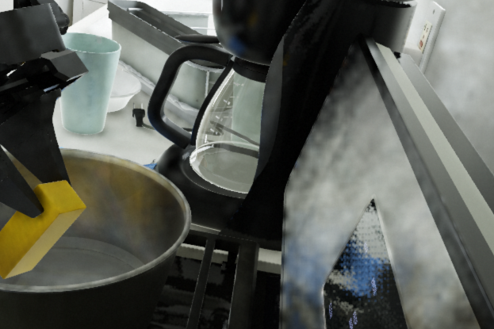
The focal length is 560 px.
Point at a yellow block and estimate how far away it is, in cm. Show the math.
Pixel: (25, 232)
Edge pixels: (15, 212), (52, 245)
Size in the image = √((52 − 15)² + (245 − 212)²) = 50 px
Physical size ≈ 3.8 cm
Depth = focal length × physical size ÷ size in the image = 560 × 3.8 ÷ 50 = 42.6 cm
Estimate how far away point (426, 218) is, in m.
0.227
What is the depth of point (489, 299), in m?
0.167
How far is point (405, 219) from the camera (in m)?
0.247
